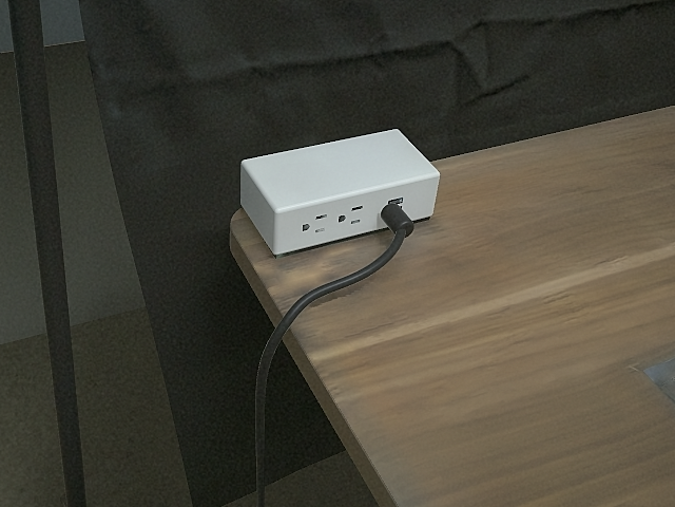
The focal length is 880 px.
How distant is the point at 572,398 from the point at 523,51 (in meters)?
0.410

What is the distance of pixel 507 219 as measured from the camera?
722 mm

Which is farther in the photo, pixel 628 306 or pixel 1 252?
pixel 1 252

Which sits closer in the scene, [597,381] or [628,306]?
[597,381]

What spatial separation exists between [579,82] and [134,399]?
1050 mm

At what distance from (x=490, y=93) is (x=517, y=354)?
35.5cm

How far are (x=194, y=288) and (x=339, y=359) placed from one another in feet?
0.878

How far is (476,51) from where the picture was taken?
832 millimetres

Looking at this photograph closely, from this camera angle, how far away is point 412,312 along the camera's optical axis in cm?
63.1

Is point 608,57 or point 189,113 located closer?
point 189,113

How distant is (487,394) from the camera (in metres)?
0.579

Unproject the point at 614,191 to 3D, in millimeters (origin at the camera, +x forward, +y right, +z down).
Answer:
(765, 241, -54)

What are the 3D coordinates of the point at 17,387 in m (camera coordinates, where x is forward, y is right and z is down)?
(1.637, -0.595, 0.248)

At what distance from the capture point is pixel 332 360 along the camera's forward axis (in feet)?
1.932

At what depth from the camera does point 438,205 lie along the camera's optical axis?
0.728 metres

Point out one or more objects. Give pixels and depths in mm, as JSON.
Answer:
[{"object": "white box", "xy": [321, 204], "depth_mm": 644}]

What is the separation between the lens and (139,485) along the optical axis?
150.4cm

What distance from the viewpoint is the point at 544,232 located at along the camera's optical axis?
2.339 ft
